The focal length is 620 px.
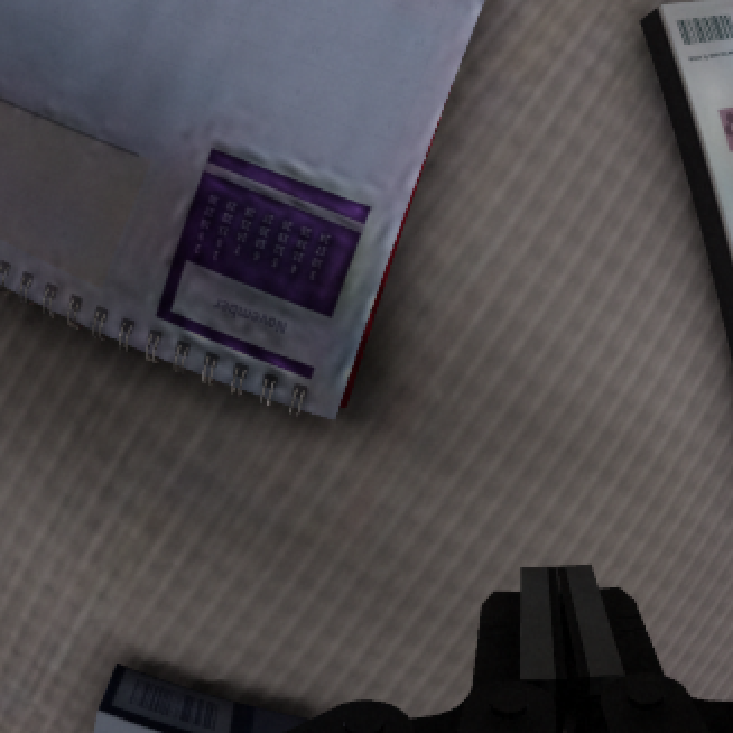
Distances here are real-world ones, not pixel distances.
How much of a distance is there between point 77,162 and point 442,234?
0.352 ft

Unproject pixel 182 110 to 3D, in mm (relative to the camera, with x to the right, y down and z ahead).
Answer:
(-53, -65, 155)

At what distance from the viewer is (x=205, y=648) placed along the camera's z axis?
189 mm

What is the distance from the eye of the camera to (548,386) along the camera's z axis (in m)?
0.185

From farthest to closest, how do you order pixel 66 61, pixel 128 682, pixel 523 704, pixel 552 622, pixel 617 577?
pixel 617 577
pixel 128 682
pixel 66 61
pixel 552 622
pixel 523 704

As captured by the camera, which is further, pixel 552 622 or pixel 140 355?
pixel 140 355

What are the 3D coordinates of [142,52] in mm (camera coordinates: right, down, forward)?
(-67, -81, 152)

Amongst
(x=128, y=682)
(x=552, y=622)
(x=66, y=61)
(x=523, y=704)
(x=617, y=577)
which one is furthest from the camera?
(x=617, y=577)

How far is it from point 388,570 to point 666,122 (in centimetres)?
17.1

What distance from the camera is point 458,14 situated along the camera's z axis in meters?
0.155

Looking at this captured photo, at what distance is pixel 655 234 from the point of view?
0.181 metres

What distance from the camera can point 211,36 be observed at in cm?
15.2

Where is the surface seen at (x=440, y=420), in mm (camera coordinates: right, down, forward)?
(21, 16, 183)

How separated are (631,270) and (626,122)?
49mm

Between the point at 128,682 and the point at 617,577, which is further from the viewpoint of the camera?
the point at 617,577

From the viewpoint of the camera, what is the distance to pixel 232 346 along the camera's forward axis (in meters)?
0.165

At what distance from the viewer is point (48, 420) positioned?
0.578ft

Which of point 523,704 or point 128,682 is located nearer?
point 523,704

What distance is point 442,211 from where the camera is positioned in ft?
0.575

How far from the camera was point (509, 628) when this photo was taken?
0.101 meters

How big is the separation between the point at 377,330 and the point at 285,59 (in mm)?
80

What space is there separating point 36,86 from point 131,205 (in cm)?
4.7

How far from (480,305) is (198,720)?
0.157 meters
